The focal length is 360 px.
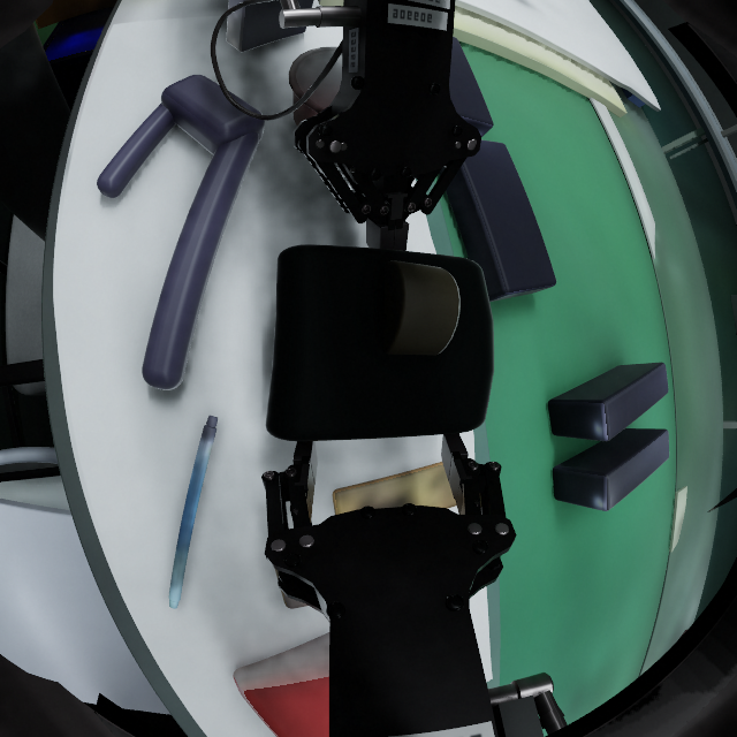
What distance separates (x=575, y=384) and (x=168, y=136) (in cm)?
40.1

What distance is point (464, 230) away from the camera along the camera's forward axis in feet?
0.852

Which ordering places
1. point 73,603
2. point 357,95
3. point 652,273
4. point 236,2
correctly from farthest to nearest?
point 652,273, point 73,603, point 236,2, point 357,95

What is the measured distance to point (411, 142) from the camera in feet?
0.461

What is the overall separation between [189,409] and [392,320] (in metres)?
0.129

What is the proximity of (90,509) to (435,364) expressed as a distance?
0.730ft

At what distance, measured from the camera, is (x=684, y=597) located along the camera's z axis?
1.411ft

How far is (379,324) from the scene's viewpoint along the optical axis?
0.530 feet

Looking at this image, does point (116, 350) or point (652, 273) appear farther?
point (652, 273)

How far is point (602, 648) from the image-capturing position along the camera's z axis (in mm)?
325

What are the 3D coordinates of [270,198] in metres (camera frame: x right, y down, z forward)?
(-0.066, -0.113, 0.216)

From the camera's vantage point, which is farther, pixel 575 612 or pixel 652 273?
pixel 652 273

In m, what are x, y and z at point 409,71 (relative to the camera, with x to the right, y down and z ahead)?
(0.017, -0.125, 0.115)

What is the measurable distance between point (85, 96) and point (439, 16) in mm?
278

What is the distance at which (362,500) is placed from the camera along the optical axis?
21.9cm

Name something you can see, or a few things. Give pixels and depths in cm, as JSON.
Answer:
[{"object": "black tape dispenser", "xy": [331, 369], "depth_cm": 15.4}, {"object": "pen", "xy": [179, 582], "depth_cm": 17.3}]

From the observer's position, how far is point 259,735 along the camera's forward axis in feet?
0.581

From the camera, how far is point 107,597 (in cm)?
16.1
